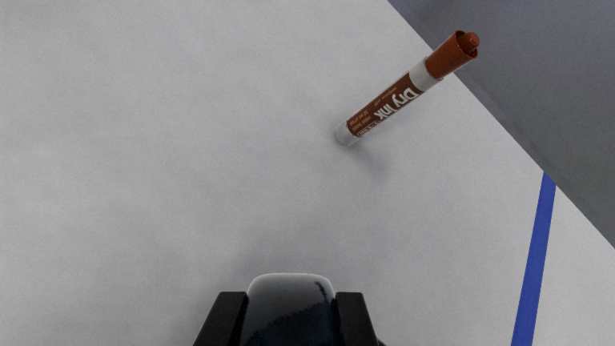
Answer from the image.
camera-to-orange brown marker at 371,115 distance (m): 0.253
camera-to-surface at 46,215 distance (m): 0.176
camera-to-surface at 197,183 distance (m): 0.219
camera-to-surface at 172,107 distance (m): 0.228
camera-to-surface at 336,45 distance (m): 0.327
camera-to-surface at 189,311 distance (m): 0.193
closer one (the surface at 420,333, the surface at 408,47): surface at 420,333
